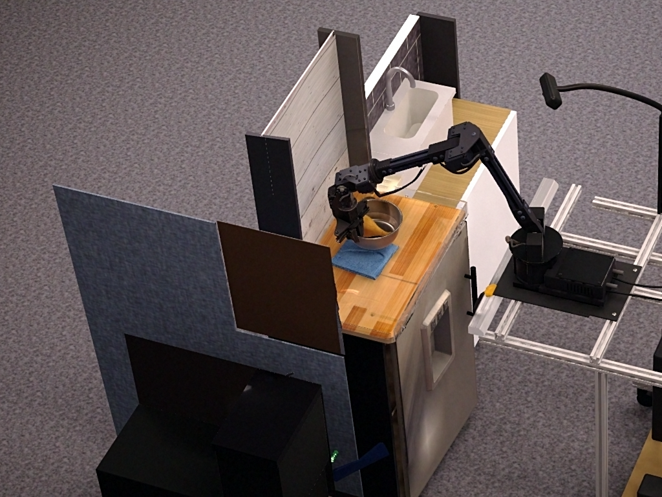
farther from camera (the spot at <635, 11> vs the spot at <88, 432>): The spot at <635, 11>.
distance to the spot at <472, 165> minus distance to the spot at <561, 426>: -71 centimetres.
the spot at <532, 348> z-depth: 422 centimetres.
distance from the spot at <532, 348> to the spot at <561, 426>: 67 centimetres.
